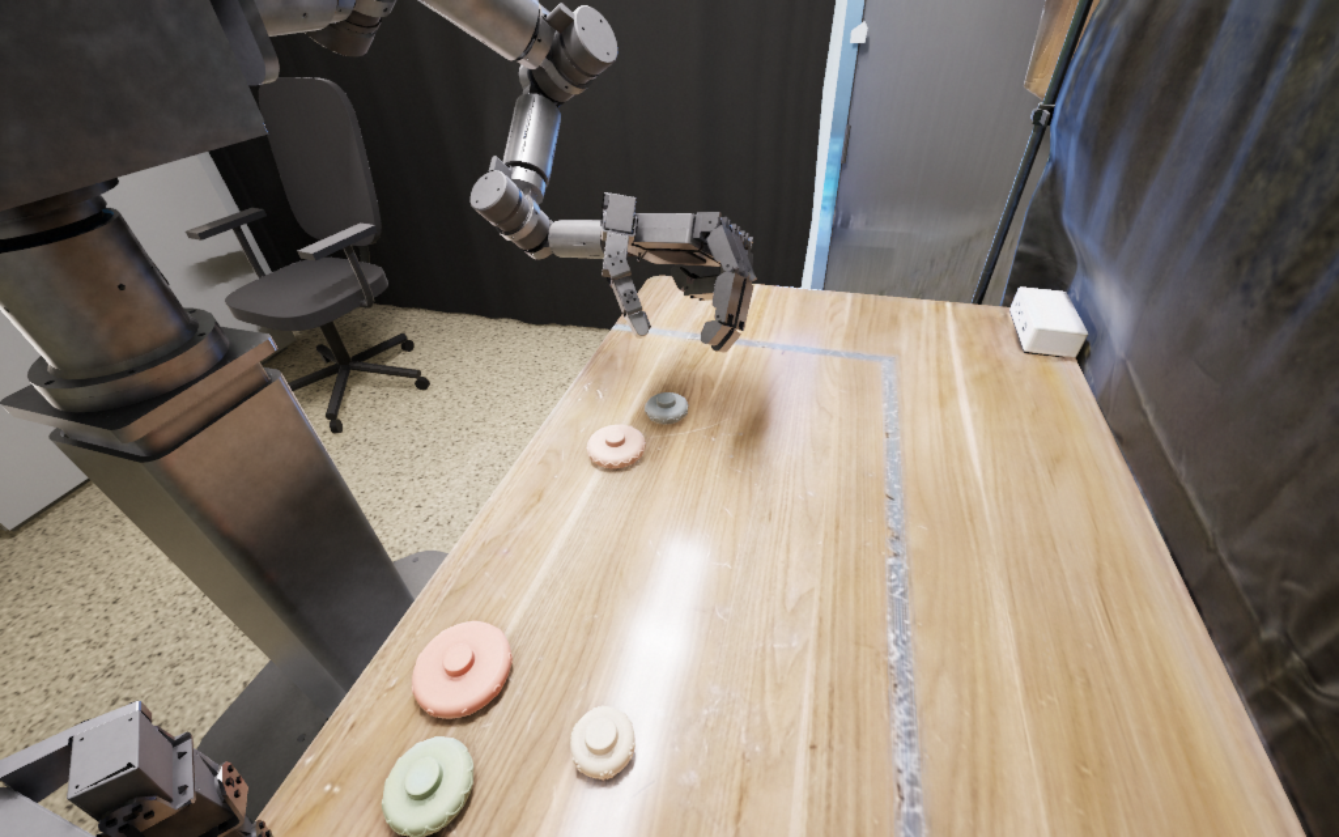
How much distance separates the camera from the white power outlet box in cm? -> It's roughly 84.4cm from the lens.
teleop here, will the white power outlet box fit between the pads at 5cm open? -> No.
